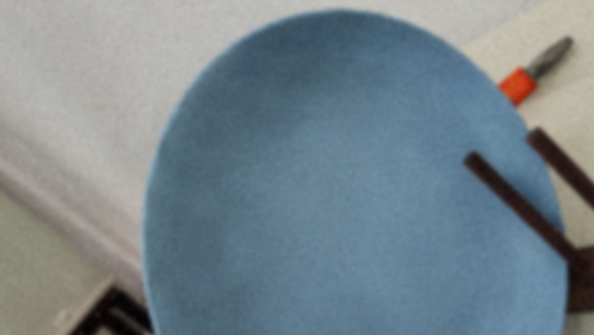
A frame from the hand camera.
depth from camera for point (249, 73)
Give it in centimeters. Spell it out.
twenty-six centimetres
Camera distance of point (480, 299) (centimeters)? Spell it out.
twenty-nine centimetres
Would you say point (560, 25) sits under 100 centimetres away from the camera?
yes
